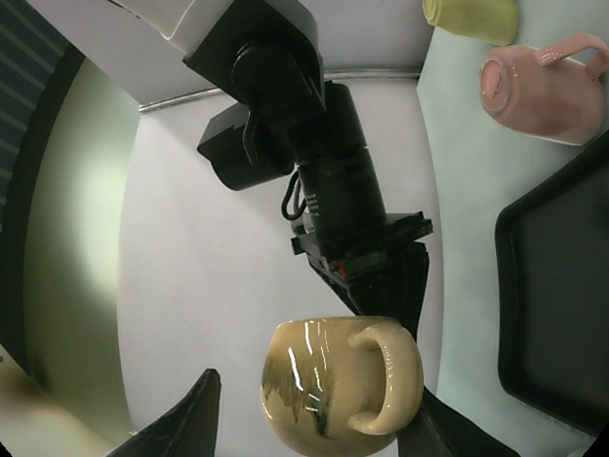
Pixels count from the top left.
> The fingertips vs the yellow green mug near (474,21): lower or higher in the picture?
Lower.
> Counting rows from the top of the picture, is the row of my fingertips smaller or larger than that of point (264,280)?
Larger.
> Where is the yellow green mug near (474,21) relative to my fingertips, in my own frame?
Right: 20.0 cm, up: 30.2 cm, forward: 10.7 cm.
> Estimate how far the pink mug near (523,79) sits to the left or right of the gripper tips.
Right: 15.5 cm.
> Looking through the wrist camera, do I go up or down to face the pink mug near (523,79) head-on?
Up.
